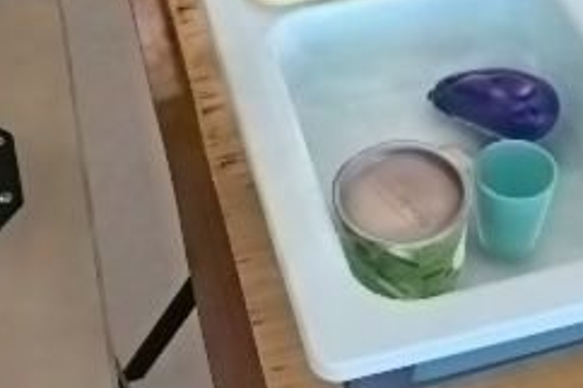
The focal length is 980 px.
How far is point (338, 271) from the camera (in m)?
0.433
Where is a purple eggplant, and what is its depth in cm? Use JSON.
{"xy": [526, 95], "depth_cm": 53.2}
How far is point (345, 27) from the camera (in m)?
0.563
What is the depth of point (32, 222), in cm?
58.4
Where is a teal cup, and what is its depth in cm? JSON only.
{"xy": [516, 201], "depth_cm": 46.4}
